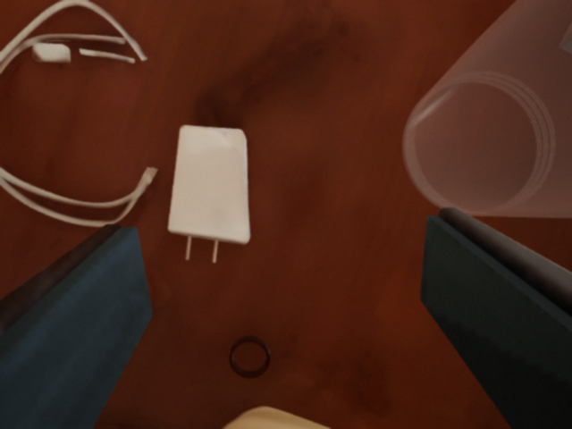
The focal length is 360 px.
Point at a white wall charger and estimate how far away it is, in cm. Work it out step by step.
Pixel: (219, 155)
Edge pixels: (208, 239), (216, 127)
Size in the image = √((216 − 208)² + (239 − 127)²) = 112 px
Physical size ≈ 5.3 cm
Depth = focal length × physical size / size in the image = 360 × 5.3 / 112 = 17.0 cm
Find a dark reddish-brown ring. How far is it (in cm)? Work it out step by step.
Pixel: (244, 340)
Edge pixels: (249, 336), (249, 378)
Size in the image = 378 − 336 = 42 px
Physical size ≈ 2.1 cm
Depth = focal length × physical size / size in the image = 360 × 2.1 / 42 = 18.0 cm
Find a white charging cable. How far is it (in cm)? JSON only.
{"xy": [75, 2], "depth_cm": 19.3}
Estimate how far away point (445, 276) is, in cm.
6.9
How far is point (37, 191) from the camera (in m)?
0.184
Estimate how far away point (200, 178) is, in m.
0.171
